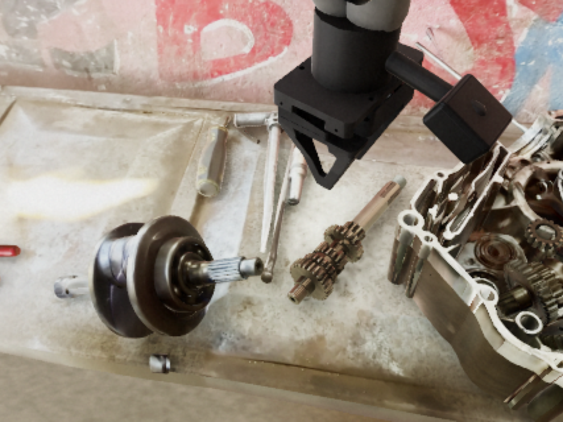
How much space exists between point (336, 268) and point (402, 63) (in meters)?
0.253

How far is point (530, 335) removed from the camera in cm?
39.8

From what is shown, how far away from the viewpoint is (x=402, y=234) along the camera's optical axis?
44.2 centimetres

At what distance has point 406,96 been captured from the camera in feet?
1.199

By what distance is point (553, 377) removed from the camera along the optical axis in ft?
1.177

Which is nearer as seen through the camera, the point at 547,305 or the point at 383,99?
the point at 383,99

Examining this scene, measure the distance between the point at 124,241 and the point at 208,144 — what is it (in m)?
0.230

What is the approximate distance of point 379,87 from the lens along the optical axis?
329 mm

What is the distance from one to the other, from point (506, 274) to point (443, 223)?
0.245 feet

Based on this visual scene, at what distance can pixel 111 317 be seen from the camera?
1.502ft

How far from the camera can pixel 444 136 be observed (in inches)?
11.94

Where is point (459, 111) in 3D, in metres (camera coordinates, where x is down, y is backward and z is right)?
(-0.059, -0.293, 0.106)

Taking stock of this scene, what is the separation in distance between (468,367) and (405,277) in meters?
0.104

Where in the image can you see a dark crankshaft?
(136, 274)

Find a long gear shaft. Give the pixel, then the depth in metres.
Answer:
(327, 259), 0.506 metres

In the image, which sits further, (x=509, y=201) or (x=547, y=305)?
(x=509, y=201)

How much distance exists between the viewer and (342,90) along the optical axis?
0.326 metres

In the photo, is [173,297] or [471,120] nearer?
[471,120]

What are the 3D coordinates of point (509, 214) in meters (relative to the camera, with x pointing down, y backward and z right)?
(0.003, -0.510, 0.237)
